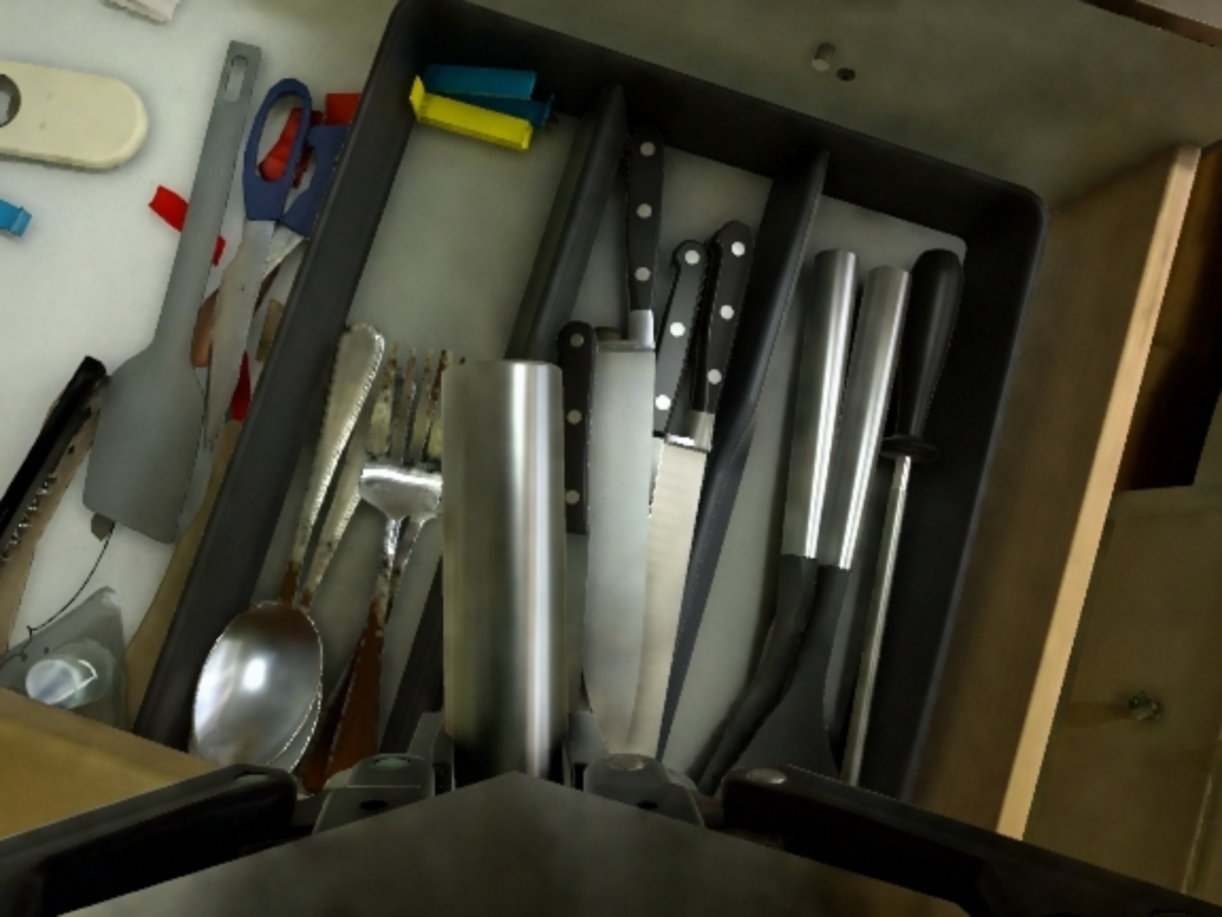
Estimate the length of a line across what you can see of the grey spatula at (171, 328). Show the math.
Actual size ≈ 26.3 cm
Opposite edges: (127, 527), (235, 40)
Size in the image = √((235 − 127)² + (527 − 40)²) = 499 px
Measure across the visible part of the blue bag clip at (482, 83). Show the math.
Actual size ≈ 6.6 cm
Opposite edges: (428, 65), (550, 106)
Size in the image = √((550 − 428)² + (106 − 65)²) = 129 px
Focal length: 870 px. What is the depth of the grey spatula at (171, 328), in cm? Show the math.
Distance = focal length × actual size ÷ size in the image = 870 × 26.3 ÷ 499 = 45.9 cm
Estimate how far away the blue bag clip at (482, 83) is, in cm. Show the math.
Distance = focal length × actual size ÷ size in the image = 870 × 6.6 ÷ 129 = 44.5 cm
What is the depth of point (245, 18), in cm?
47.3
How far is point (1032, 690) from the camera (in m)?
0.351
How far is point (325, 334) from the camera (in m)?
0.431
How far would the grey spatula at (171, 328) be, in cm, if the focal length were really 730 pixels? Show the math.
Distance = focal length × actual size ÷ size in the image = 730 × 26.3 ÷ 499 = 38.5 cm
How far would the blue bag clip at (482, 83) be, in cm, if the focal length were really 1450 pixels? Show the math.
Distance = focal length × actual size ÷ size in the image = 1450 × 6.6 ÷ 129 = 74.2 cm
